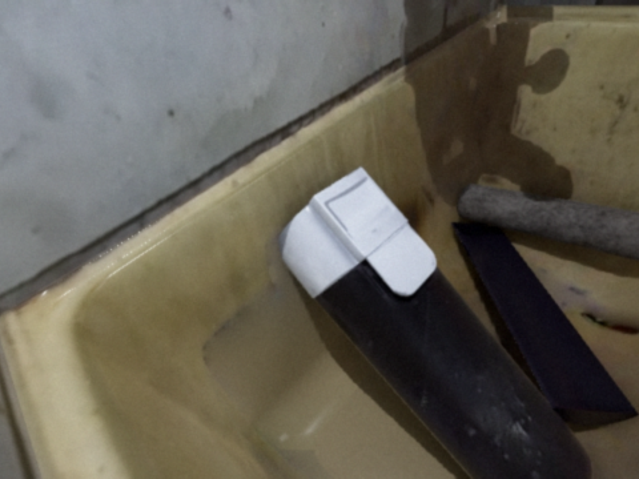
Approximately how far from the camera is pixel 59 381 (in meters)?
0.152

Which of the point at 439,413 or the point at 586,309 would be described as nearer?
the point at 439,413

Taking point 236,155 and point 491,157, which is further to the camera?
point 491,157

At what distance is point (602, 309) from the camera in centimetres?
42.5

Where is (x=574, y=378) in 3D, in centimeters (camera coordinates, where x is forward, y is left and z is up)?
(33.7, -24.7, -13.5)

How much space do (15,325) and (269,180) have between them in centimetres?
17.1

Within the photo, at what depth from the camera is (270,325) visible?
317mm

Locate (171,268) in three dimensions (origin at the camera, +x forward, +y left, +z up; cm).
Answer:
(22.5, 9.9, -1.9)

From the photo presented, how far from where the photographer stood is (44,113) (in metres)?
0.158

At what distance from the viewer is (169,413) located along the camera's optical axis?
20.2 centimetres

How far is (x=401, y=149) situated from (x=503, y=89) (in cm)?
20.6

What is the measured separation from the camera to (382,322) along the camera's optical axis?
269mm

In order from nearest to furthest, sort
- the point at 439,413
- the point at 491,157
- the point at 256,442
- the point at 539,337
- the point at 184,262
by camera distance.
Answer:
1. the point at 184,262
2. the point at 439,413
3. the point at 256,442
4. the point at 539,337
5. the point at 491,157

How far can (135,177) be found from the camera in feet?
0.655

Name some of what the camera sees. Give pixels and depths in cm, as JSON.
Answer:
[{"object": "dark plastic panel", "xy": [507, 272], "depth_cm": 46.4}, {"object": "gray roller brush", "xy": [535, 212], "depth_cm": 45.0}]

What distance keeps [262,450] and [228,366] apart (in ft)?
0.385

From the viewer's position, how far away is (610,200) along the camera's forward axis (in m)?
0.441

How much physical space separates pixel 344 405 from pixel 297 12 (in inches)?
14.89
